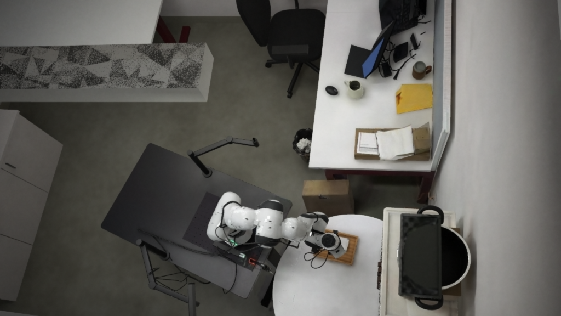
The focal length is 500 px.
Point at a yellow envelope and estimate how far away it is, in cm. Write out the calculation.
Position in the image: (416, 97)
Opposite edges: (396, 99), (432, 96)
Apparent size = √((432 - 396)² + (99 - 96)²) = 36 px
Real size ≈ 22.8 cm
Depth = focal length × real size / apparent size = 500 × 22.8 / 36 = 316.7 cm
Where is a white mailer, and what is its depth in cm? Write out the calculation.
Position in the image: (389, 140)
Opposite edges: (378, 147), (412, 139)
Apparent size = √((412 - 378)² + (147 - 139)²) = 35 px
Real size ≈ 20.7 cm
Depth = focal length × real size / apparent size = 500 × 20.7 / 35 = 295.7 cm
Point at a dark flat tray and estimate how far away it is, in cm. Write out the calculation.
Position in the image: (412, 263)
Opposite edges: (419, 213), (419, 297)
Apparent size = 297 - 213 = 84 px
Real size ≈ 29.9 cm
Depth = focal length × real size / apparent size = 500 × 29.9 / 84 = 178.0 cm
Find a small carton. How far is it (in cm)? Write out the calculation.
Position in the image: (418, 137)
Opposite edges: (420, 126), (423, 151)
Apparent size = √((423 - 420)² + (151 - 126)²) = 25 px
Real size ≈ 15.5 cm
Depth = focal length × real size / apparent size = 500 × 15.5 / 25 = 310.0 cm
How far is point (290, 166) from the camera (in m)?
4.016
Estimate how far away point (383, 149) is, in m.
3.030
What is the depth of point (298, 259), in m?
2.980
